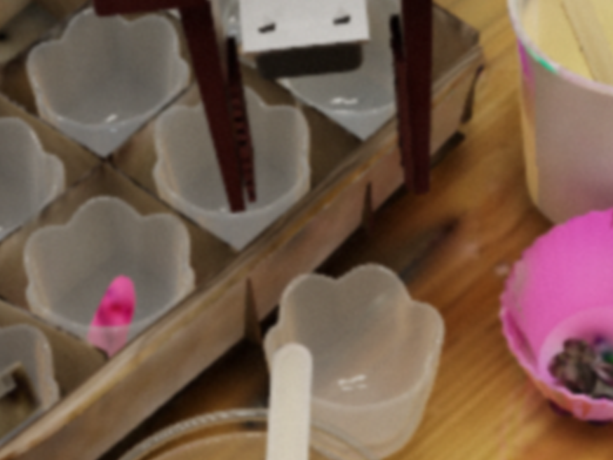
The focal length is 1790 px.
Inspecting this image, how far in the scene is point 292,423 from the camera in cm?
46.8

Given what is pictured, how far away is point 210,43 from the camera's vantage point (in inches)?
17.24

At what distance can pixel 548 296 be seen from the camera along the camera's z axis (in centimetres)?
59.4

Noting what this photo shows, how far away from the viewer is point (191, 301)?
0.535 metres

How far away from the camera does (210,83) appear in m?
0.447
